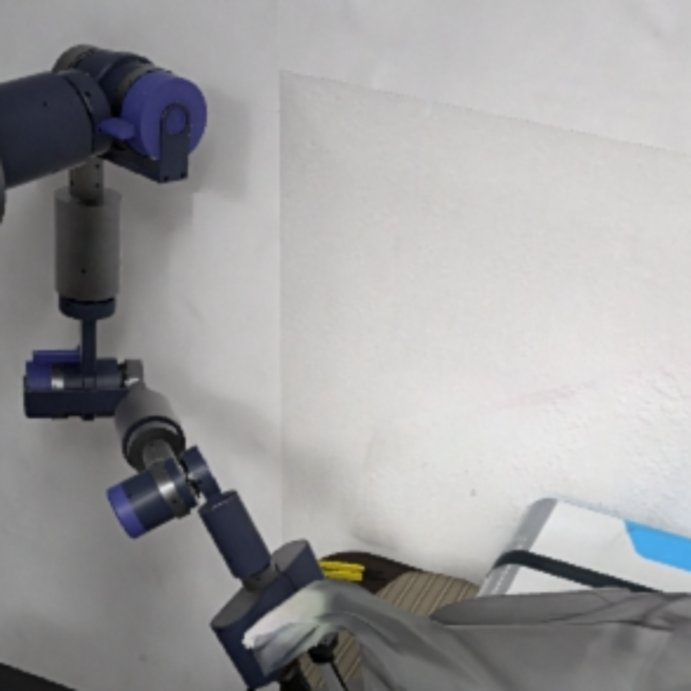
Query: Checking: how far is the spot at (x=351, y=586) from my camera right now? Roughly is fine.
Result: The camera is 1.2 meters from the spot at (x=351, y=586).
Query: Which is closer: the spot at (x=325, y=645), the spot at (x=377, y=656)?
Result: The spot at (x=377, y=656).
Query: Let me know the depth of the spot at (x=452, y=598). Roughly is fine.
Result: Somewhere near 1.6 meters.
Query: Need the farther of the spot at (x=407, y=577) and the spot at (x=55, y=90) from the camera.
Result: Looks like the spot at (x=407, y=577).
